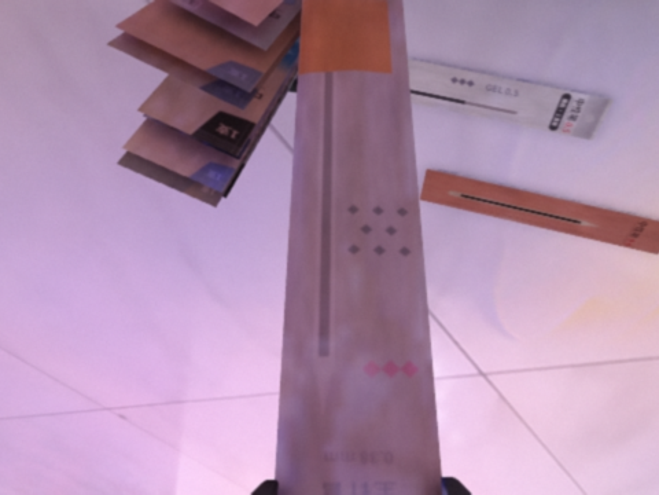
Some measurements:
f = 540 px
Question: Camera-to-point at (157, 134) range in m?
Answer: Maybe 0.178 m.

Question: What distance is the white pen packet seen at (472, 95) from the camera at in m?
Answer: I'd say 0.336 m.

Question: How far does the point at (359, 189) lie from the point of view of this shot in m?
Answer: Around 0.132 m.

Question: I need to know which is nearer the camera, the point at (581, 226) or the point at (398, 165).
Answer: That's the point at (398, 165).

